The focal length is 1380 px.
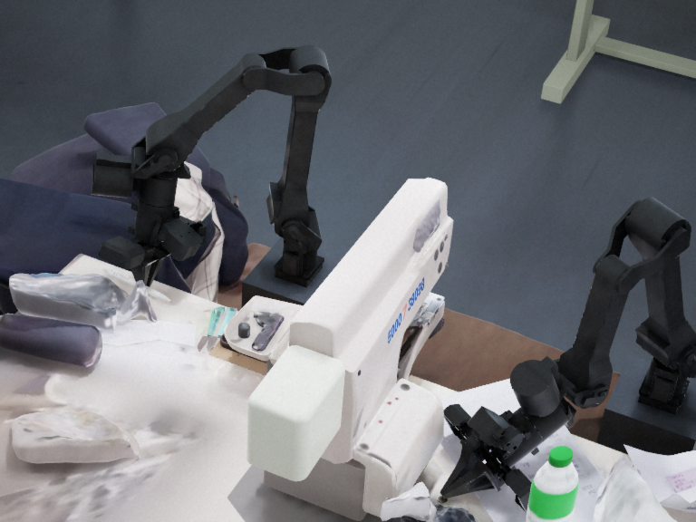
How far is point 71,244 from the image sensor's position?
2.35 m

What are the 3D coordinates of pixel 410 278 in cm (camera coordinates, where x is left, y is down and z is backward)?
(-8.3, 2.4, -185.1)

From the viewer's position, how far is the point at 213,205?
2553mm

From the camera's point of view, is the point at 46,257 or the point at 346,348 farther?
the point at 46,257

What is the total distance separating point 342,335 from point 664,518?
1.575 feet

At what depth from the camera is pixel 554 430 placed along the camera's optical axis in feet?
6.24

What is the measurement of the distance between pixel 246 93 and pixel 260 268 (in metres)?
0.36

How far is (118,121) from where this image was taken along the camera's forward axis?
2648mm

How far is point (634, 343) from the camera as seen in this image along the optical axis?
334.3cm

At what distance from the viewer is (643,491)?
1.79 m

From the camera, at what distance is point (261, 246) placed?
2.79m

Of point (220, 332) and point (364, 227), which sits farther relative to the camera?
point (364, 227)

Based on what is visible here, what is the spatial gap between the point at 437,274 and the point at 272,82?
0.38 metres

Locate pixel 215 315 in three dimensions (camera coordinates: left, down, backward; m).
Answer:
(0.210, 0.087, -2.174)

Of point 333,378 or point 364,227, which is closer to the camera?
point 333,378

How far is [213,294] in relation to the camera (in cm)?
259.1

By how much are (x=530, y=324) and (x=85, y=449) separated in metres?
1.70
